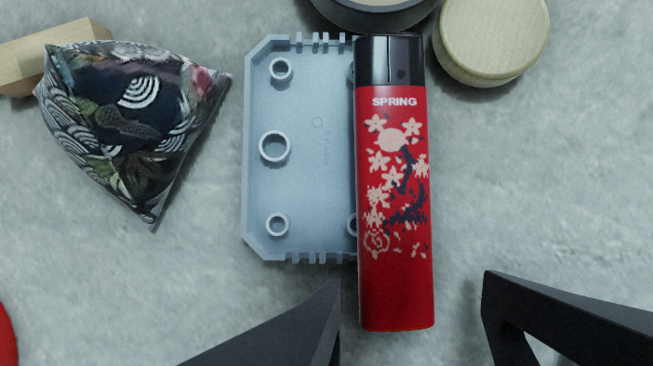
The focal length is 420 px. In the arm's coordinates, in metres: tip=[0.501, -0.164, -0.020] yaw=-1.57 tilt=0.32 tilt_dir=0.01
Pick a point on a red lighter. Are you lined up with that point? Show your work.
Red lighter: pixel (402, 91)
Going straight down, the gripper lands at: (408, 291)
Error right in the image ≈ -0.003 m
Error up in the image ≈ 0.056 m
Image right, in the arm's axes = (cos(yaw), sin(yaw)) = (cos(-1.57), sin(-1.57)) = (0.001, -1.000)
Image up, in the arm's axes = (-sin(yaw), cos(yaw)) = (1.000, 0.001)
Move = error right · image right + error up · image up = -0.003 · (0.001, -1.000) + 0.056 · (1.000, 0.001) = (0.056, 0.003) m
Target = tip + move = (0.501, -0.164) + (0.056, 0.003) = (0.557, -0.161) m
Distance to move = √(0.056² + 0.003²) = 0.056 m
Lined up (within 0.02 m)? 0.056 ≥ 0.02, so no
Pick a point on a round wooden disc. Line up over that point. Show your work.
Round wooden disc: pixel (484, 16)
Going straight down, the gripper lands at: (408, 291)
Error right in the image ≈ 0.022 m
Error up in the image ≈ 0.080 m
Image right, in the arm's axes = (cos(yaw), sin(yaw)) = (cos(-1.57), sin(-1.57)) = (0.001, -1.000)
Image up, in the arm's axes = (-sin(yaw), cos(yaw)) = (1.000, 0.001)
Move = error right · image right + error up · image up = 0.022 · (0.001, -1.000) + 0.080 · (1.000, 0.001) = (0.080, -0.022) m
Target = tip + move = (0.501, -0.164) + (0.080, -0.022) = (0.581, -0.186) m
Distance to move = √(0.080² + (-0.022)²) = 0.083 m
Lined up already (within 0.02 m)? 0.083 ≥ 0.02, so no
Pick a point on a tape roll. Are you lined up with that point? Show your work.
Tape roll: pixel (419, 2)
Going straight down, the gripper lands at: (408, 291)
Error right in the image ≈ 0.002 m
Error up in the image ≈ 0.082 m
Image right, in the arm's axes = (cos(yaw), sin(yaw)) = (cos(-1.57), sin(-1.57)) = (0.001, -1.000)
Image up, in the arm's axes = (-sin(yaw), cos(yaw)) = (1.000, 0.001)
Move = error right · image right + error up · image up = 0.002 · (0.001, -1.000) + 0.082 · (1.000, 0.001) = (0.082, -0.002) m
Target = tip + move = (0.501, -0.164) + (0.082, -0.002) = (0.583, -0.166) m
Distance to move = √(0.082² + (-0.002)²) = 0.082 m
Lined up (within 0.02 m)? 0.082 ≥ 0.02, so no
